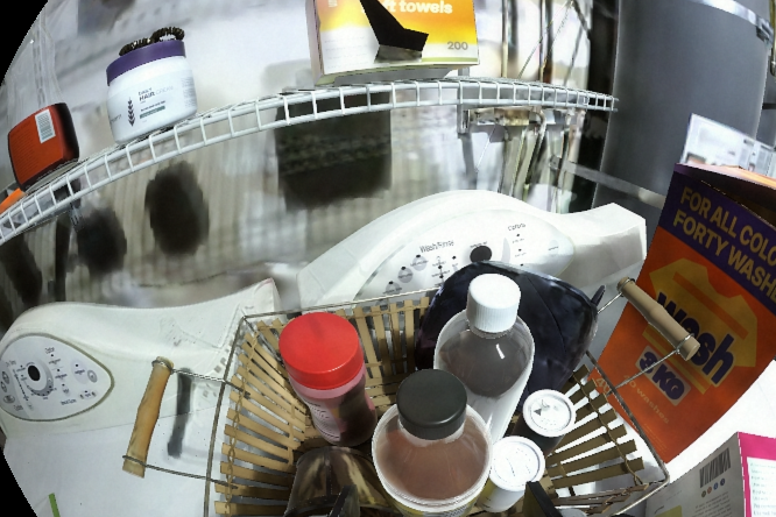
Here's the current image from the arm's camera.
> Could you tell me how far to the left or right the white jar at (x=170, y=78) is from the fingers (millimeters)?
left: 241
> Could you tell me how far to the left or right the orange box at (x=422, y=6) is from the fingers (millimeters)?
left: 12
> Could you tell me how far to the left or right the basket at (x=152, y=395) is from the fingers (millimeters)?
left: 227
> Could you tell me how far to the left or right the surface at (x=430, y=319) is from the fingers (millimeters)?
left: 3
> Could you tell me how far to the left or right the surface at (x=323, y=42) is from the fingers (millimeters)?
left: 110
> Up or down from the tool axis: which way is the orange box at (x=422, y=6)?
up
